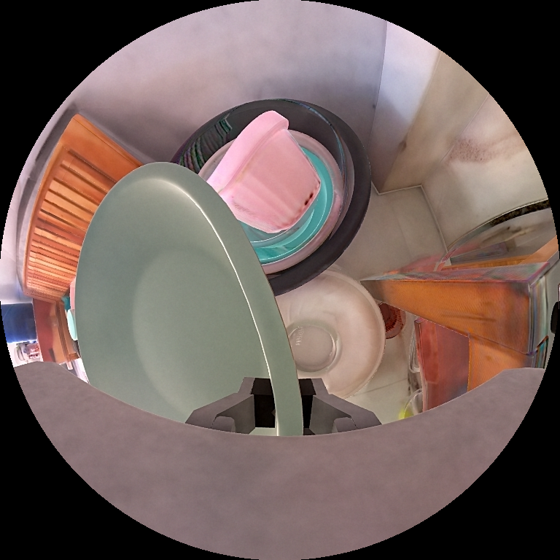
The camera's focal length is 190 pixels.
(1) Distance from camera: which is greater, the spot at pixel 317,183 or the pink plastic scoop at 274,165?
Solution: the spot at pixel 317,183
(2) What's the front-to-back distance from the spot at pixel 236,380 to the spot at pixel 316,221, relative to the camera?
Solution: around 306 millimetres
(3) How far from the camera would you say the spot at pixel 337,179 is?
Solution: around 289 millimetres
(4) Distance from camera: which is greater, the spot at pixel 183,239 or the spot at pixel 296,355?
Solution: the spot at pixel 296,355
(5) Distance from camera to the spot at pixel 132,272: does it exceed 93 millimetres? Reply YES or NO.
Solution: YES
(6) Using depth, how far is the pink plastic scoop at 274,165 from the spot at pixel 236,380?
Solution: around 212 millimetres
